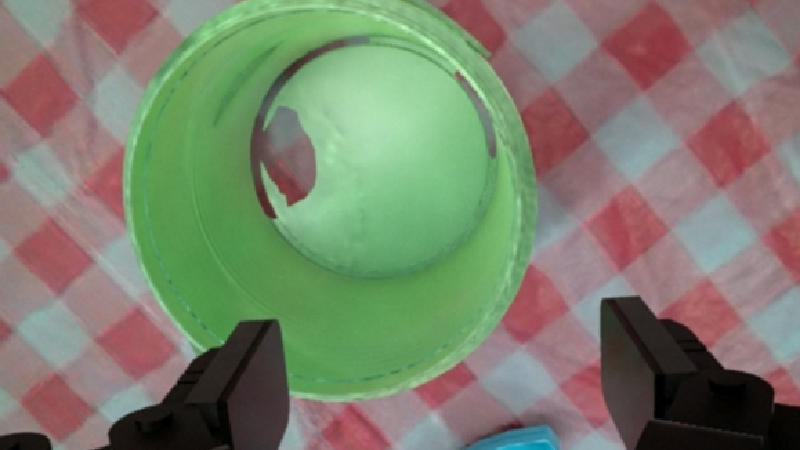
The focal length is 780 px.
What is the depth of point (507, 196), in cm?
31.1
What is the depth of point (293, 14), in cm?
26.3
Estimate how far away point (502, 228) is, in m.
0.313
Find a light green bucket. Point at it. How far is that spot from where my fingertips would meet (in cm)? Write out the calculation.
Where the fingertips would meet: at (443, 357), depth: about 15.1 cm
Light green bucket: at (354, 327), depth: about 33.6 cm
Forward = object depth - fingertip depth = 33.6 - 15.1 = 18.5 cm
Right of the fingertips: about -3.8 cm
Down from the fingertips: about 1.7 cm
Distance = sqrt(forward^2 + right^2 + down^2) = sqrt(18.5^2 + (-3.8)^2 + 1.7^2) = 19.0 cm
